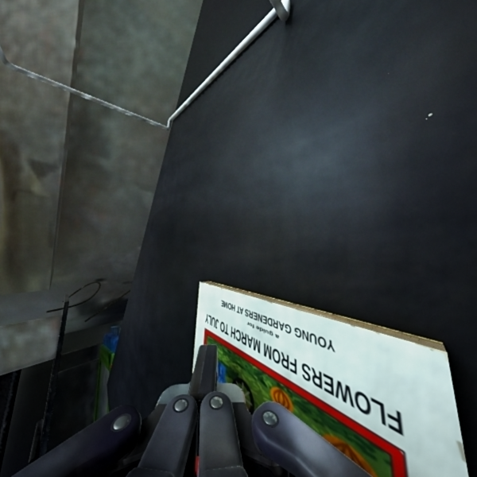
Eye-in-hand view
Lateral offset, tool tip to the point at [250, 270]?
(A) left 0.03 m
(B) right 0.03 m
(B)
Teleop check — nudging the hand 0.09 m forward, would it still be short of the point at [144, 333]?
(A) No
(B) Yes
(B)
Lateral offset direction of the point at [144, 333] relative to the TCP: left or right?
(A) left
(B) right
(A)
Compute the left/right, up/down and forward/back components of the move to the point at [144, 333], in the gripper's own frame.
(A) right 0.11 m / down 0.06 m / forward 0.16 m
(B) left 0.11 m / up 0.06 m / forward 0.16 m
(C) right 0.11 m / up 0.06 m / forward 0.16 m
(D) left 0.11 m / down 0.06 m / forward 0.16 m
(D)
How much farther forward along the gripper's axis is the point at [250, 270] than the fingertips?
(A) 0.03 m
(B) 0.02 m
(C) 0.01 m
(C)
